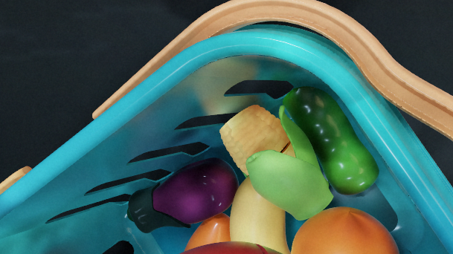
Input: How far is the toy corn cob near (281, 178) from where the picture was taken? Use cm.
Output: 24.5 centimetres
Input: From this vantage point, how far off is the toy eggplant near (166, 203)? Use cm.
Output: 28.7 centimetres
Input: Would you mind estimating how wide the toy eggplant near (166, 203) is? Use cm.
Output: 3.3 centimetres
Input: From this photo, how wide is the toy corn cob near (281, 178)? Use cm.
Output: 4.0 centimetres
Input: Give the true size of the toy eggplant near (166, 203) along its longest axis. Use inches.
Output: 2.9 inches
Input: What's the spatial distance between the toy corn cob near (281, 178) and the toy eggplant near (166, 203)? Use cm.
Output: 8.3 centimetres
